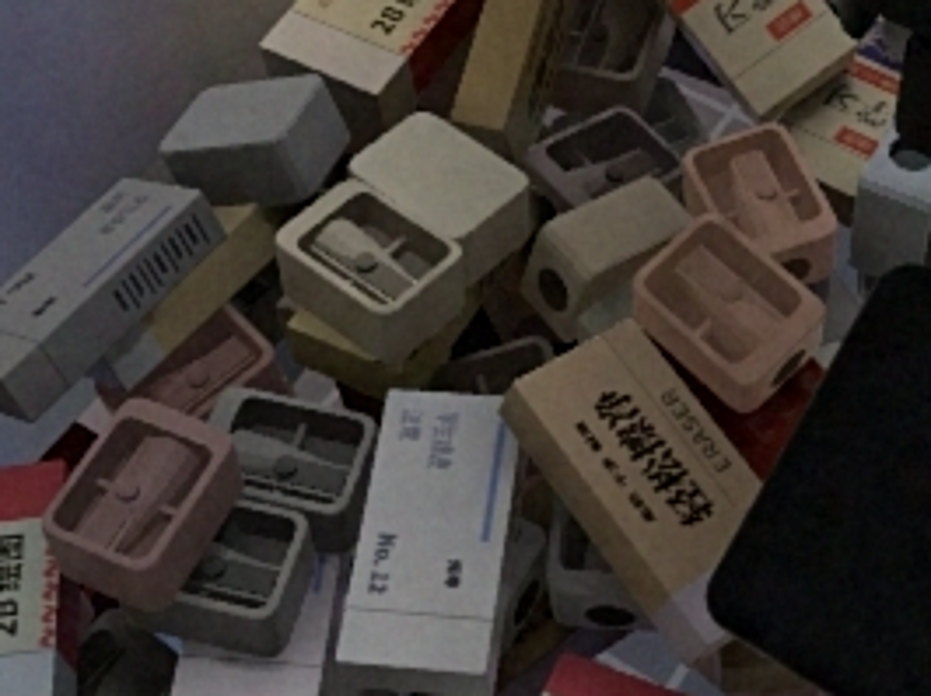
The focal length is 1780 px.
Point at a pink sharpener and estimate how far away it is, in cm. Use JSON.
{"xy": [180, 470], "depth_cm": 27.9}
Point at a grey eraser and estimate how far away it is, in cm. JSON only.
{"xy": [85, 302], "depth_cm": 29.2}
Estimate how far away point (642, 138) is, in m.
0.341
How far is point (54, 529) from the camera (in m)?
0.269
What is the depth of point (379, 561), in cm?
27.9
